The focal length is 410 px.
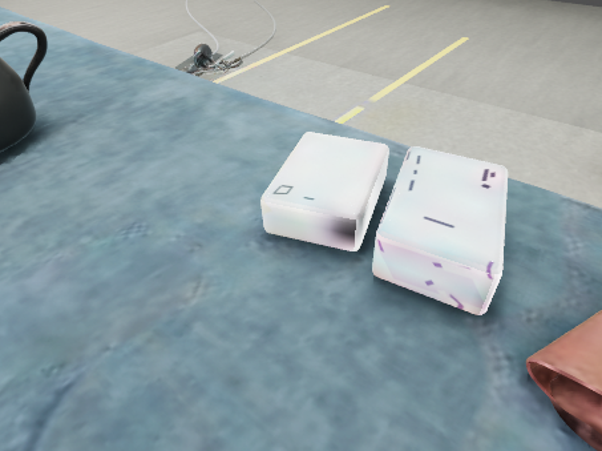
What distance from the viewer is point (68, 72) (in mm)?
398

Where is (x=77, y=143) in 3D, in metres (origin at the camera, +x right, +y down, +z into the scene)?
(-0.160, -0.059, 0.298)

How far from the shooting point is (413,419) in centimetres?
14.8

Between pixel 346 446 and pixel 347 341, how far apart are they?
0.040m

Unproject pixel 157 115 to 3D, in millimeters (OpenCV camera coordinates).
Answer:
(-113, -87, 327)

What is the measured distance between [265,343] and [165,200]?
0.384 feet

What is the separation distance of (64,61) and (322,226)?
370 millimetres

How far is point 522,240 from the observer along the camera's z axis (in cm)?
21.2

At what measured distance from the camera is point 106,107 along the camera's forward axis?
0.340 meters

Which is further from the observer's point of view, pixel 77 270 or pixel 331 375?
pixel 77 270

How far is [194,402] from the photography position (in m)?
0.155

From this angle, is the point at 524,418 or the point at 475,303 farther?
the point at 475,303

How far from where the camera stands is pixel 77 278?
202 millimetres

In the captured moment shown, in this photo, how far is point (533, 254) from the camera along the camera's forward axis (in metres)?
0.204

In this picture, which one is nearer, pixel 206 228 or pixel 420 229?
pixel 420 229

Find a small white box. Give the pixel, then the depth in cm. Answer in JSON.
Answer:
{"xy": [326, 206], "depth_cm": 19.7}

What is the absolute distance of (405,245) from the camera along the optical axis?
0.567 ft

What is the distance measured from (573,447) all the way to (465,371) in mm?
39
